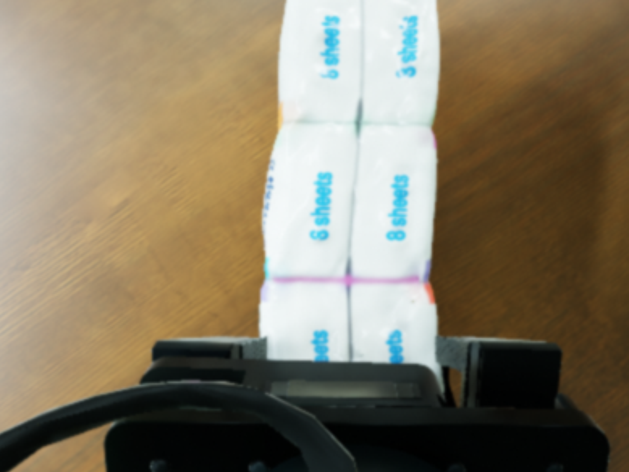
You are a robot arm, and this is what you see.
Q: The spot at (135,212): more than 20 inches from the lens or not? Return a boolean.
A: False
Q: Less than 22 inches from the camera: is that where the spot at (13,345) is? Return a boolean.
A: True
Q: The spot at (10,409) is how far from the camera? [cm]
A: 27.6
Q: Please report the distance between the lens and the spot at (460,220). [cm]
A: 27.4
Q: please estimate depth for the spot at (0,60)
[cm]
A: 27.3
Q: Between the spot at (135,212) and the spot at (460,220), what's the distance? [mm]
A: 160
